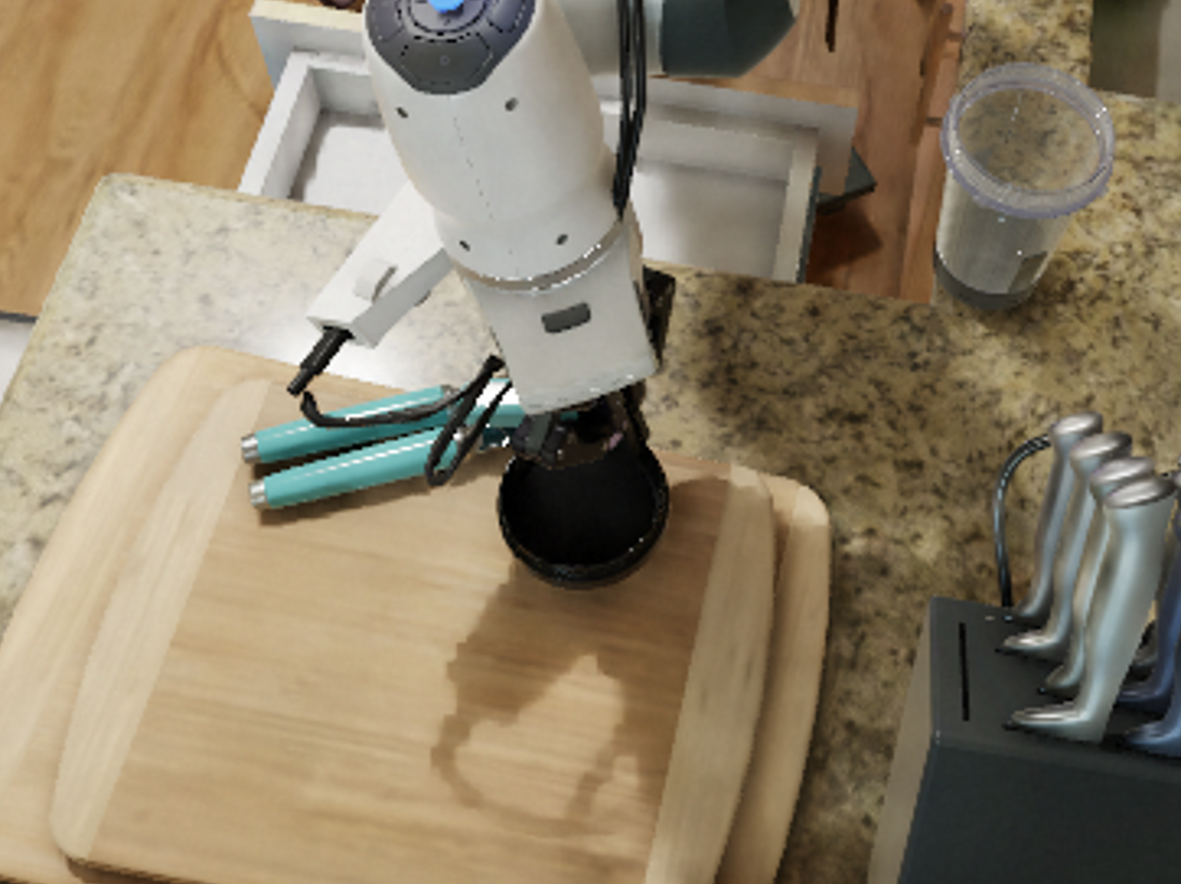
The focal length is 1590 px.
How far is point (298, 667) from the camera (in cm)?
87.2
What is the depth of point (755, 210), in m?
1.236
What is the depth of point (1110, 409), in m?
1.029
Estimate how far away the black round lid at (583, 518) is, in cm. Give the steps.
Physical size ≈ 9.3 cm
Opposite edges: (499, 529), (668, 507)
Apparent size = √((668 - 499)² + (529 - 507)²) = 170 px
Depth = focal length × physical size / apparent size = 1590 × 9.3 / 170 = 87.0 cm
